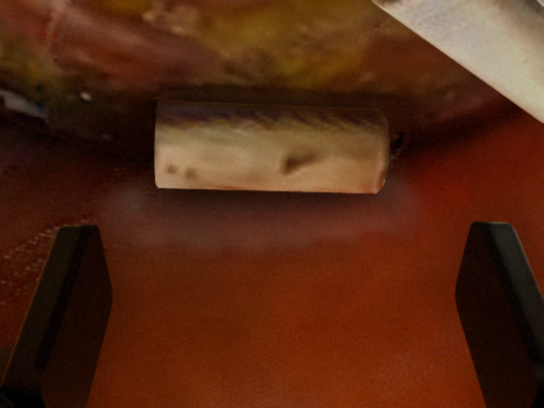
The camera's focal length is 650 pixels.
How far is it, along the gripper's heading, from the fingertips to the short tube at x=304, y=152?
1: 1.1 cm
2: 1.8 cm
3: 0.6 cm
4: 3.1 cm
4
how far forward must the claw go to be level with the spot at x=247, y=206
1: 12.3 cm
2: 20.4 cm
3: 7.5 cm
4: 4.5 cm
4
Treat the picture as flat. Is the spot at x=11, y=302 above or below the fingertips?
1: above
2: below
2
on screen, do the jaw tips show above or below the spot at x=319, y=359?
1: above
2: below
1
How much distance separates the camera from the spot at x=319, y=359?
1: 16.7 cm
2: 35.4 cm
1
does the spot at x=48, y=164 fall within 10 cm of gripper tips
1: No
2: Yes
2
